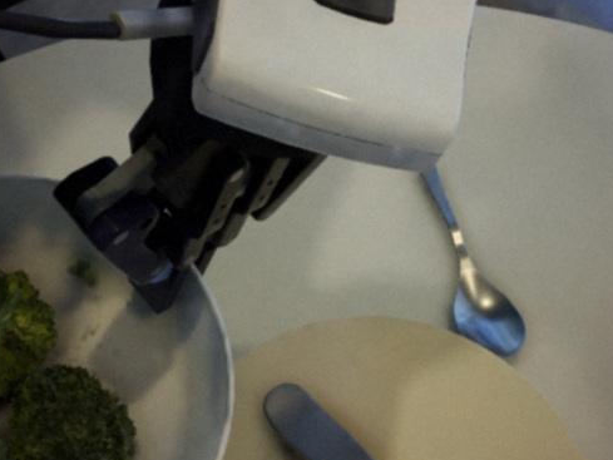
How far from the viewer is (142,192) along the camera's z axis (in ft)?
1.18

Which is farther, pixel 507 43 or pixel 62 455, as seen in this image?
pixel 507 43

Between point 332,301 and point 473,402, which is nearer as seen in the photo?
point 473,402

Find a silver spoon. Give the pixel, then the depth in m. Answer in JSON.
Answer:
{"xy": [487, 324], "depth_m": 0.655}

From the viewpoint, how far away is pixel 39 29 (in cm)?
27.7

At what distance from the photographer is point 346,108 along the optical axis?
0.833 feet

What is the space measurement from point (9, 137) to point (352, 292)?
0.24 meters

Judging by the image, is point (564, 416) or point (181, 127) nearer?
point (181, 127)

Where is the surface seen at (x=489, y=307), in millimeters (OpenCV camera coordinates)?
(111, 47, 661)

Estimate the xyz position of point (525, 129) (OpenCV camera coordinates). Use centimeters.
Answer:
(14.5, -6.6, 72.0)

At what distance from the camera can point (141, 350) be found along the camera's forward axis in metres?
0.46

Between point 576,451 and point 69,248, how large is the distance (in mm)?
247

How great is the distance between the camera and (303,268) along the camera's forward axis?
0.66m

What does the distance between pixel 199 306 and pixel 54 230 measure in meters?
0.07

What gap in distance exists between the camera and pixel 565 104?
73.2 cm

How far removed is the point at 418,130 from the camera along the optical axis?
0.26 m

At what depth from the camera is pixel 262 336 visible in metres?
0.64

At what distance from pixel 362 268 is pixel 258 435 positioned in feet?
0.65
